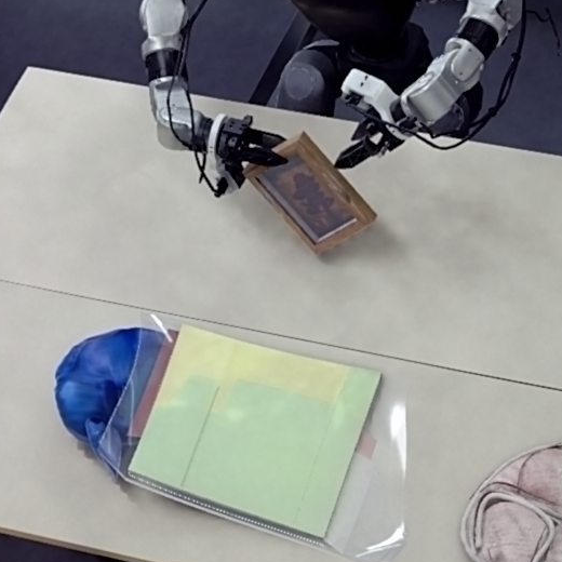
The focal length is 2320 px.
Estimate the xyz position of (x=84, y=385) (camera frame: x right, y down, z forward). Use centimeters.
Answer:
(-27.9, 14.8, 331.7)

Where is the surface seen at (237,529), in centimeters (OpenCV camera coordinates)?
(-6.1, 34.7, 324.9)

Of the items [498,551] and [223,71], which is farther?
[223,71]

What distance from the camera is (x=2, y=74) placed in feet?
16.045

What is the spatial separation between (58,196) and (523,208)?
0.734 m

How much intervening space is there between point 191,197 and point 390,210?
1.040 feet

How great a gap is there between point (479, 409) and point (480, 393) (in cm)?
2.5

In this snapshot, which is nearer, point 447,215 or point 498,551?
point 498,551

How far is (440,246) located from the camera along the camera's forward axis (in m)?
3.460

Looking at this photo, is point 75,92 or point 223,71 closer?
point 75,92

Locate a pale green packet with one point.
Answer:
(278, 410)

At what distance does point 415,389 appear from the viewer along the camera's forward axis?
3323 millimetres

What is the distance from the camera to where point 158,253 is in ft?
11.669

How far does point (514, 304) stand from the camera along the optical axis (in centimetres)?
337.5

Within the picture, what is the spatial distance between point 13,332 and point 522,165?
0.809 m

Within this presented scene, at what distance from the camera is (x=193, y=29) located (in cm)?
485.9

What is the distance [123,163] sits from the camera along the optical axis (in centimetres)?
367.2

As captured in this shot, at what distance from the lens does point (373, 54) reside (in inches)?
146.84
